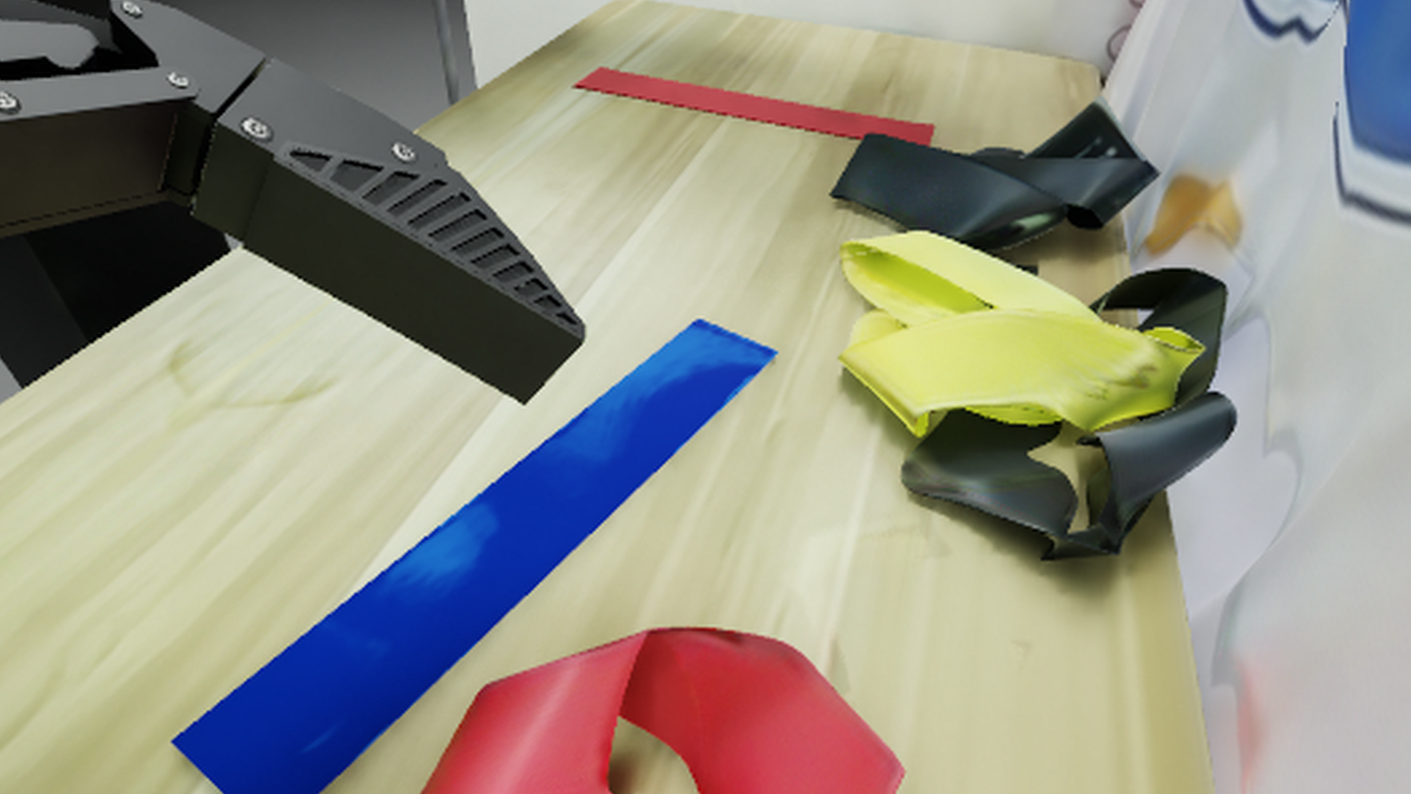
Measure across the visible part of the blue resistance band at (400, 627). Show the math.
True size ≈ 28.5 cm
Endpoints: (220, 789), (733, 332)
Size in pixels = √((733 - 220)² + (789 - 332)²) = 687 px
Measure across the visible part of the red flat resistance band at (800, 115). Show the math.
True size ≈ 29.2 cm
Endpoints: (582, 77), (930, 138)
Size in pixels = √((930 - 582)² + (138 - 77)²) = 353 px
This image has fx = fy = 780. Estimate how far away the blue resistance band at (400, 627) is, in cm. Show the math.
Distance = focal length · true size / size in pixels = 780 · 28.5 / 687 = 32.4 cm
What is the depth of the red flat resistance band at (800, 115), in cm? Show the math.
Distance = focal length · true size / size in pixels = 780 · 29.2 / 353 = 64.5 cm
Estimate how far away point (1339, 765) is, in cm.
18.8
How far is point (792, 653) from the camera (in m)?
0.224
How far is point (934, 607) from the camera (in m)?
0.289
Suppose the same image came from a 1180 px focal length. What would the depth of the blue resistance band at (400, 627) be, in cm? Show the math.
Distance = focal length · true size / size in pixels = 1180 · 28.5 / 687 = 49.0 cm
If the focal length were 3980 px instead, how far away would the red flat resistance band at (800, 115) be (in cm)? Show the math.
Distance = focal length · true size / size in pixels = 3980 · 29.2 / 353 = 329.2 cm
